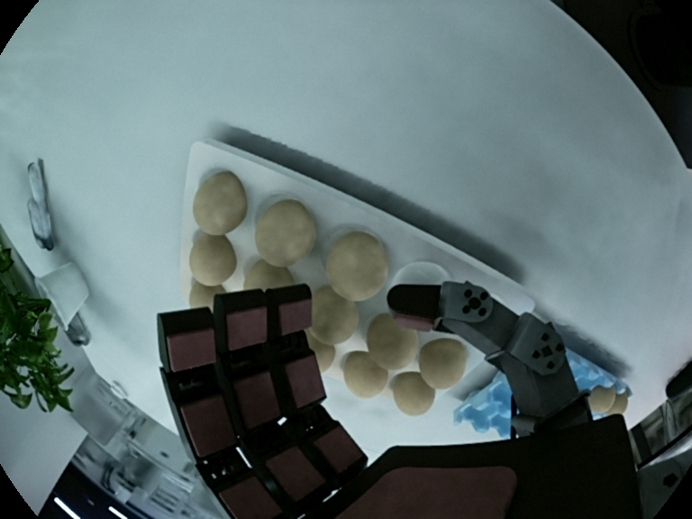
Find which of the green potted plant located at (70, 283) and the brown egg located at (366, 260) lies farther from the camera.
the green potted plant

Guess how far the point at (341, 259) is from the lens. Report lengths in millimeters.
167 millimetres

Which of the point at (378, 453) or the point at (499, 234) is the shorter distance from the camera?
the point at (499, 234)

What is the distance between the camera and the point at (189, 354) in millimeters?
107 millimetres

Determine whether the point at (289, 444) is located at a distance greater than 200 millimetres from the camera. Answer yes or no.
no

